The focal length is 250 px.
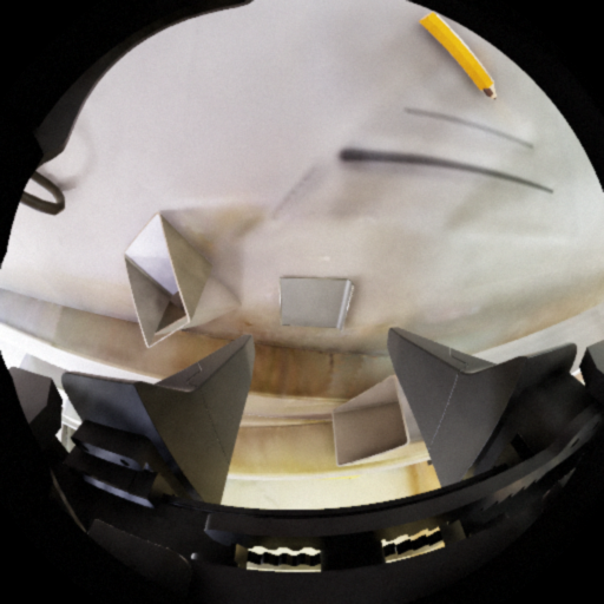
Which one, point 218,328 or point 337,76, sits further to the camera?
point 218,328

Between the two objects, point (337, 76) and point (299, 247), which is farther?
point (299, 247)

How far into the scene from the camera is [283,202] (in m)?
0.12

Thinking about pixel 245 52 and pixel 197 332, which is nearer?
pixel 245 52

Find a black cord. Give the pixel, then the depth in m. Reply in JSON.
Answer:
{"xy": [54, 209], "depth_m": 0.079}

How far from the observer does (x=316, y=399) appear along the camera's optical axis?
17.2 cm

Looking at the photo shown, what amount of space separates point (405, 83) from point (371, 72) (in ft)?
0.05

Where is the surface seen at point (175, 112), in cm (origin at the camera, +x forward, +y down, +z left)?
(8.0, -8.6, 5.8)

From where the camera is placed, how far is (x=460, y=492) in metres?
0.03

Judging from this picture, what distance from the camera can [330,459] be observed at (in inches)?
6.94

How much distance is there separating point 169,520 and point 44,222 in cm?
20.6

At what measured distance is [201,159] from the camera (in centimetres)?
9.8

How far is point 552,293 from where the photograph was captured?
16.1 centimetres

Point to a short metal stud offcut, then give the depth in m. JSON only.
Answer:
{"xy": [174, 267], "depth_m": 0.111}

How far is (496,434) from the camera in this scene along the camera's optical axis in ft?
0.14

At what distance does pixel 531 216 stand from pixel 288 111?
165 mm

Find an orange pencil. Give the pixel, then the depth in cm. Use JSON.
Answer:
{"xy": [483, 87], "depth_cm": 6.1}

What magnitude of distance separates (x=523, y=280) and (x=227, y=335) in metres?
0.25

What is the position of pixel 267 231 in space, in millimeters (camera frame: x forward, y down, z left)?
(129, -37, 19)

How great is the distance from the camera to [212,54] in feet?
0.20
